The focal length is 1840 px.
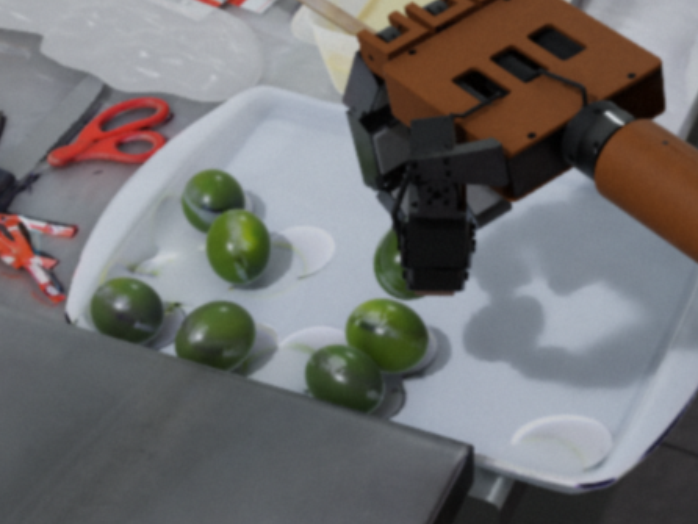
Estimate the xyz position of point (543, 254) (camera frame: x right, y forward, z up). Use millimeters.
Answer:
(144, 1364, 6)

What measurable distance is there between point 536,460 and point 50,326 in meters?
0.35

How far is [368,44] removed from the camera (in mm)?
1120

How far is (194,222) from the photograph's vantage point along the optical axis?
1.37m

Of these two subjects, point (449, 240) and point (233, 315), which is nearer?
point (449, 240)

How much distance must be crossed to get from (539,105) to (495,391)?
0.28 meters

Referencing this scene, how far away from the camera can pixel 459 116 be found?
1.05m

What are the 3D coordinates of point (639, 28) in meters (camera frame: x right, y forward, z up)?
(0.247, 1.575, 0.198)

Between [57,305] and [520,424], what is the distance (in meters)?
0.36

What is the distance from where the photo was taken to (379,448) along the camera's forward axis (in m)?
1.18

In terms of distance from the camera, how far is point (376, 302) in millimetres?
1264

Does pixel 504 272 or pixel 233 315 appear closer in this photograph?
pixel 233 315

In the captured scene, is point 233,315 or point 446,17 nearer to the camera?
point 446,17

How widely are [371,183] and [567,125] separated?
0.730ft

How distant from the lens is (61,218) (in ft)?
4.67

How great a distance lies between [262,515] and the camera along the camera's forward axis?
114.2cm

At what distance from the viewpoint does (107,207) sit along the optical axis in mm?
1399
